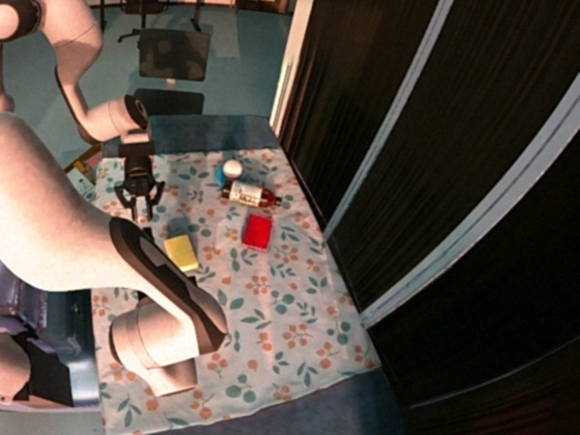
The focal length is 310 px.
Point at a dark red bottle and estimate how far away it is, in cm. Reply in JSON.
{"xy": [239, 188], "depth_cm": 97.3}
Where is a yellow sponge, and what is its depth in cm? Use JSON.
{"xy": [175, 252], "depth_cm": 81.3}
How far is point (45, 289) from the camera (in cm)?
25.7
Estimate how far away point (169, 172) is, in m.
1.042
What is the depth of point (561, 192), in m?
0.359
